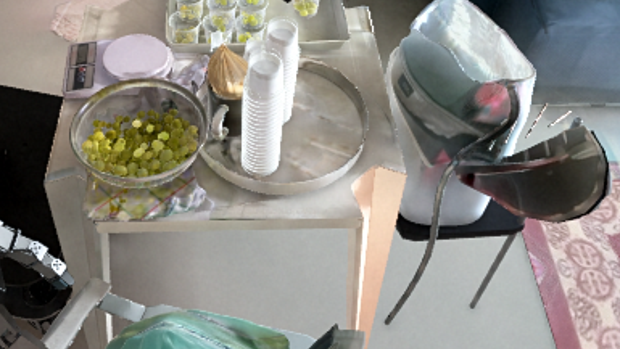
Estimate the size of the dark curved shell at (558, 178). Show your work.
Real size ~ 21.9 cm
Edges: (494, 200), (608, 162)
Size in the image = sqrt((608 - 494)**2 + (200 - 162)**2) = 120 px
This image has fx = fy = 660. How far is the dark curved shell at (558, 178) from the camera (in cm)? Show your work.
Distance = focal length * real size / size in the image = 660 * 21.9 / 120 = 120.4 cm
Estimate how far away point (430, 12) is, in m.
1.55
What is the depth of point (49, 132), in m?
1.77
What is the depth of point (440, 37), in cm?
160.2
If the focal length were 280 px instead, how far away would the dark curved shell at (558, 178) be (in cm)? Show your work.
Distance = focal length * real size / size in the image = 280 * 21.9 / 120 = 51.1 cm
